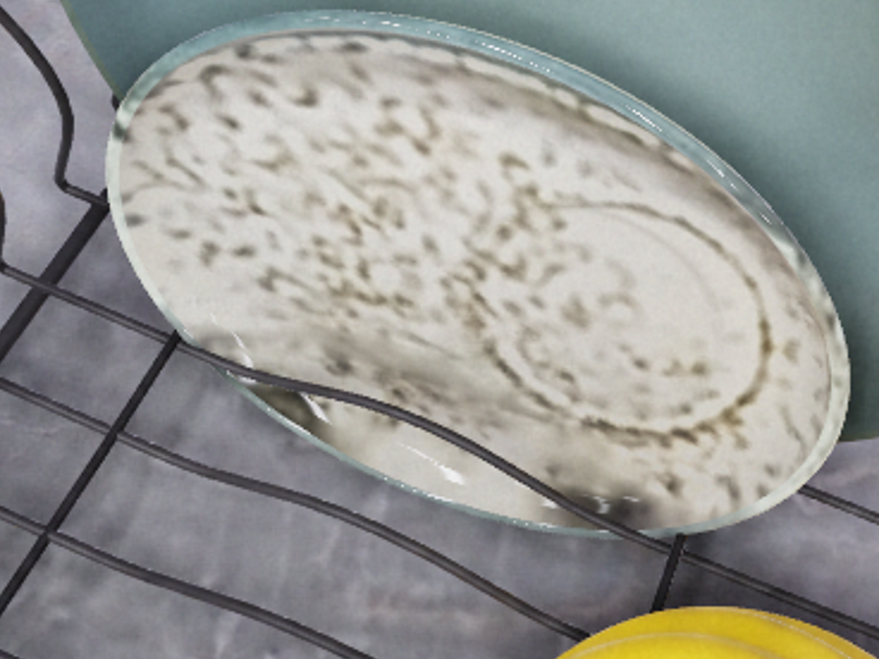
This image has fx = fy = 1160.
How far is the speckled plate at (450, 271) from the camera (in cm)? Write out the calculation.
Real span ~ 16.2 cm
Edge pixels: (126, 97), (847, 399)
Span in the image = sqrt((847 - 126)**2 + (399 - 97)**2) = 782 px
Distance from the camera = focal length * real span / span in the image = 1160 * 16.2 / 782 = 24.0 cm
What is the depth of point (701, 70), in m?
0.22
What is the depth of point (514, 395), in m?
0.27
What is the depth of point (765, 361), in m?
0.24
